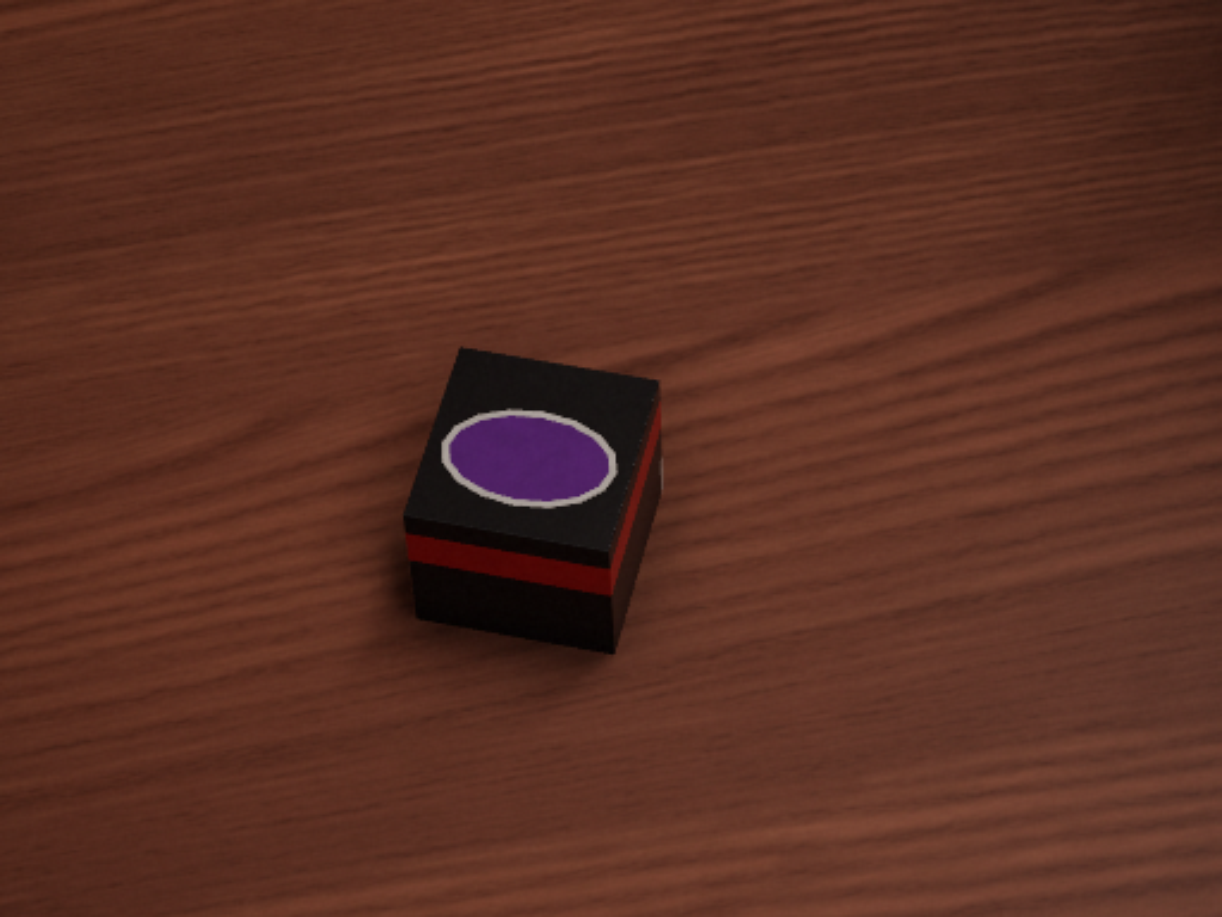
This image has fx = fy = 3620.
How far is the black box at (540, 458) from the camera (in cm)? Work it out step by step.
Physical size: about 5.6 cm
Endpoints: (508, 635), (558, 363)
Size in the image = sqrt((558 - 508)^2 + (635 - 363)^2) = 277 px
Distance from the camera = focal length * physical size / size in the image = 3620 * 5.6 / 277 = 73.2 cm
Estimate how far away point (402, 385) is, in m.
0.779
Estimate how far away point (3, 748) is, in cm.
72.6
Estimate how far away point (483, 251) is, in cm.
80.2
